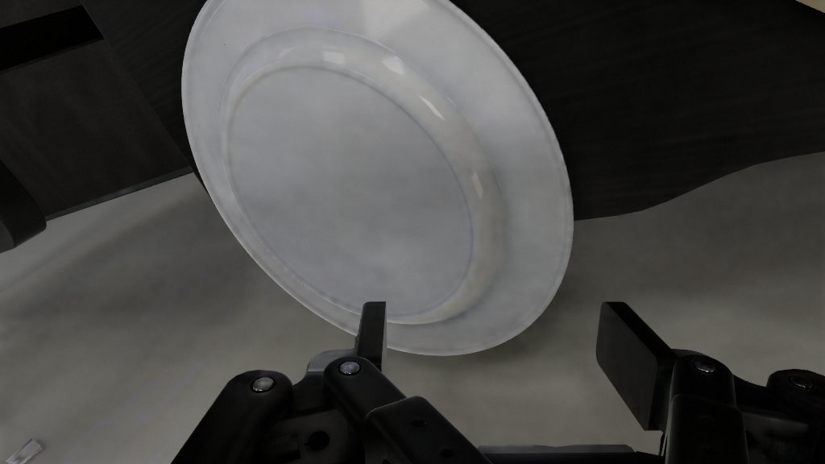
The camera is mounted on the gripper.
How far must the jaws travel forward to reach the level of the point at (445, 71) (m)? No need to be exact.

That'd be 0.02 m.

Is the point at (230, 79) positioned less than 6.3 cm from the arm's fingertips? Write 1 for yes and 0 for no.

0

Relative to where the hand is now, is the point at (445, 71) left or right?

From what I can see, left.

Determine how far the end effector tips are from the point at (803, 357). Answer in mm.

My estimate: 150 mm.

